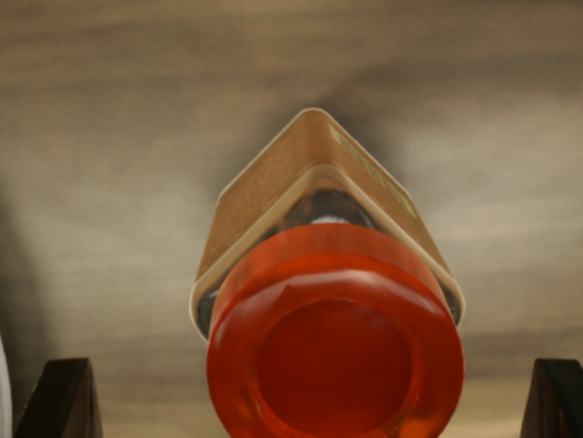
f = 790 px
Give an estimate of the distance between the spot at 338,11 and the spot at 459,37. Report lengths in millimeters. Number only.
Answer: 34
Give an estimate of the distance between the spot at 431,191 and the spot at 95,364. Report lengths in millimeters. Number only.
Answer: 118
Give an estimate of the distance between the spot at 410,209 and the spot at 79,377. Report lengths in millimeters. Number only.
Answer: 104
For the spot at 95,364 and the spot at 338,11, how much farther from the camera is the first? Report lengths in millimeters. Number only.
Answer: 33
hey which is further back, the spot at 25,258 or the spot at 79,377
Answer: spot at 25,258
What distance separates the spot at 431,191 from the camera? Report lengths in millimeters. Number only.
Answer: 232
